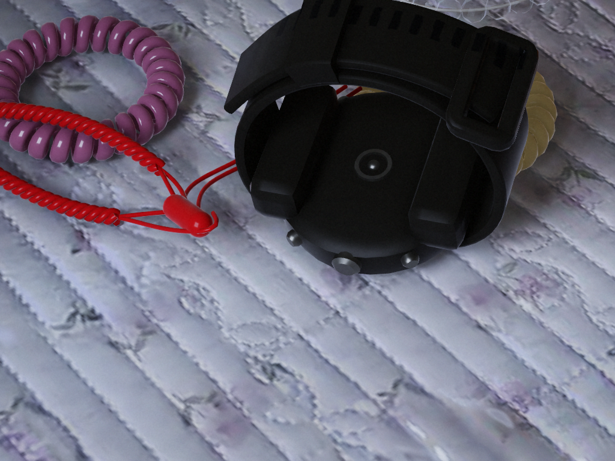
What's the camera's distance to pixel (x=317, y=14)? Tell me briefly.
Looks like 17.8 inches.
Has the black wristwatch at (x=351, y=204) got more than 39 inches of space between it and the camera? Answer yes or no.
no
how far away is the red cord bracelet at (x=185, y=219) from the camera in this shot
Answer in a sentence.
The camera is 18.4 inches from the red cord bracelet at (x=185, y=219).
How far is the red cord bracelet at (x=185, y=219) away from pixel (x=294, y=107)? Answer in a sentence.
I get 1.6 inches.
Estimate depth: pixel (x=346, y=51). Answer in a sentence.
Pixel (x=346, y=51) sits about 17.5 inches away.
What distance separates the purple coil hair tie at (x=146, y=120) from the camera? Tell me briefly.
Roughly 19.9 inches.
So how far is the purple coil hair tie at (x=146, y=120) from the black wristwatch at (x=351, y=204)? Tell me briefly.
Just about 2.6 inches.
